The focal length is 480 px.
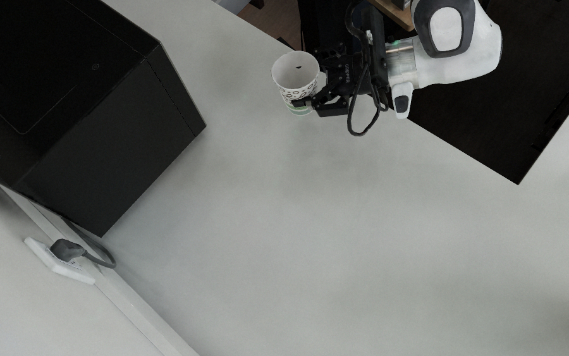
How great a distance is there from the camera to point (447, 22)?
71.2 cm

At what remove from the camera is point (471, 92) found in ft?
6.300

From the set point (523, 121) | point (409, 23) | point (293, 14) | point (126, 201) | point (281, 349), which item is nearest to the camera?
point (281, 349)

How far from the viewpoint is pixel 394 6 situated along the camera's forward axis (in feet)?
3.609

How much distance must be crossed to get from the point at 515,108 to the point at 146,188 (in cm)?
151.8

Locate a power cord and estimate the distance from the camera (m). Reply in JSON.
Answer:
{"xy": [105, 263], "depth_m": 0.820}

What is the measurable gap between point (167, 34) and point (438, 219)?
734 mm

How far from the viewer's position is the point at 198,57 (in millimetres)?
1083

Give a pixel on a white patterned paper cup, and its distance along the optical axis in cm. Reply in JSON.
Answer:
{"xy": [296, 81], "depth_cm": 92.8}

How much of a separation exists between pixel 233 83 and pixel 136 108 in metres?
0.311

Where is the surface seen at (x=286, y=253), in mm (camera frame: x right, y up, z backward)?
(3, -141, -891)

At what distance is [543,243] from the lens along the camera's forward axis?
0.842 metres

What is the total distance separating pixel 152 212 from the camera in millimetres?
956

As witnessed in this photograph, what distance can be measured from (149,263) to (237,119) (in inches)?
13.51

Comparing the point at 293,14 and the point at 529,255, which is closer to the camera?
the point at 529,255

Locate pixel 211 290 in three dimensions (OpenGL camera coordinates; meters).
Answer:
(-0.135, -0.208, -0.883)

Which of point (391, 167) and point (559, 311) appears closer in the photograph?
point (559, 311)

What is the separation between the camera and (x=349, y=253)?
2.878 feet

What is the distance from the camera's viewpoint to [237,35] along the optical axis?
1.092m
